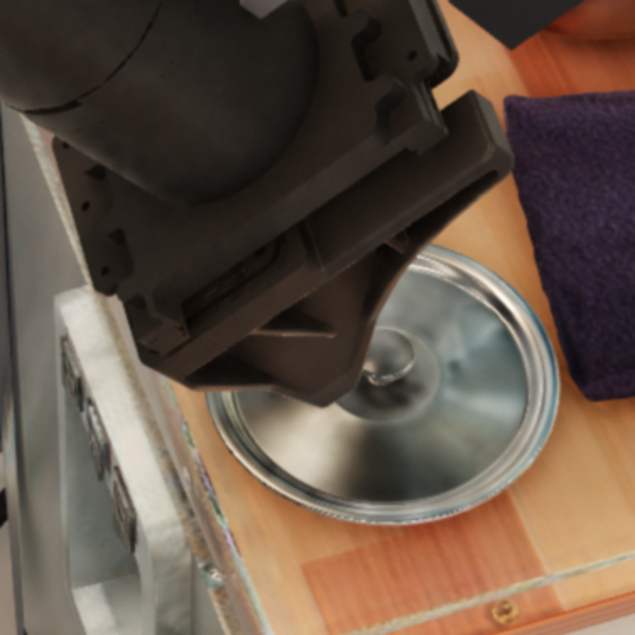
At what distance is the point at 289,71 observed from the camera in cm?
68.7

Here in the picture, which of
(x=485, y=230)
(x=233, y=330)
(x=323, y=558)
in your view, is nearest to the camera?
(x=233, y=330)

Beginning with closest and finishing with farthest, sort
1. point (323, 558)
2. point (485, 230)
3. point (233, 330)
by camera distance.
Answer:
1. point (233, 330)
2. point (323, 558)
3. point (485, 230)

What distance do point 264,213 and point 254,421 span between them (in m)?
0.130

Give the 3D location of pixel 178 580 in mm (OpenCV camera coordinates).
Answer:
(-42, 80, 931)

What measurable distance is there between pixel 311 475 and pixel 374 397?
2.9 centimetres

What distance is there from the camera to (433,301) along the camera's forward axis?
83.8cm

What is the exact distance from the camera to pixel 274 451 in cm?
80.7

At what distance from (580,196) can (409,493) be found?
0.107 m

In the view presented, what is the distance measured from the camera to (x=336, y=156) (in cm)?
68.4

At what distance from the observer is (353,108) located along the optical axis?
686mm

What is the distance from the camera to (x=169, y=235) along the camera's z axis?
70.6 centimetres

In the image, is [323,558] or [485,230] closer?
[323,558]

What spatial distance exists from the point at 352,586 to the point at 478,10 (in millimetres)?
195

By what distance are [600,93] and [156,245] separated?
8.48 inches

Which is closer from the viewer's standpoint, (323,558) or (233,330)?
(233,330)

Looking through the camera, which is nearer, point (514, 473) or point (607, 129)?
point (514, 473)

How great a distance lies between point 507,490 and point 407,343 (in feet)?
0.157

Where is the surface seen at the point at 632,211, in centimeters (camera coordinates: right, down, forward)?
(8.8, -2.9, 85.1)

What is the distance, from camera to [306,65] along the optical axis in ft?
2.273

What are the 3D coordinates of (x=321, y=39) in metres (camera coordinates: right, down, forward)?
(0.001, -0.064, 0.699)

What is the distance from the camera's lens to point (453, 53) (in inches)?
27.61

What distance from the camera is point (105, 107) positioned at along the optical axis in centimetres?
66.1
